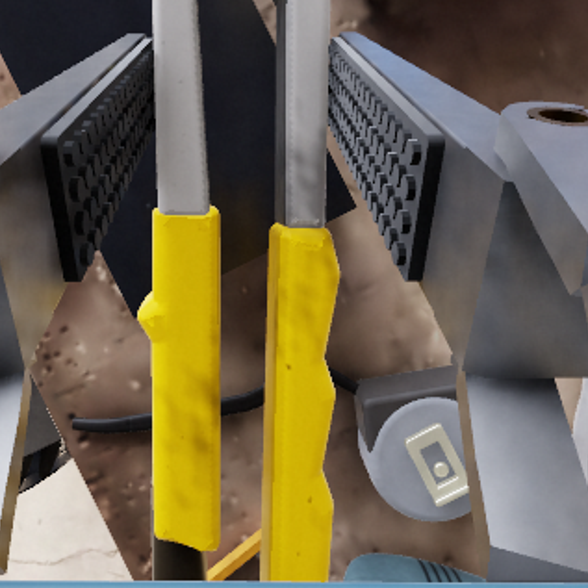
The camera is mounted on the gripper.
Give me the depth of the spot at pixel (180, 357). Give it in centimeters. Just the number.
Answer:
12
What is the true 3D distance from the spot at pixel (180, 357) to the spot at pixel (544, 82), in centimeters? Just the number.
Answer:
21
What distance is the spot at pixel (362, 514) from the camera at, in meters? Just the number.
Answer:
0.28
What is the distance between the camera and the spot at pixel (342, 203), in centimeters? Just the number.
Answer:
20
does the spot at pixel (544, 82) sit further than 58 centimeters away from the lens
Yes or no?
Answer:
No.
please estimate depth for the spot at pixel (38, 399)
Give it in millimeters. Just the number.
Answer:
726
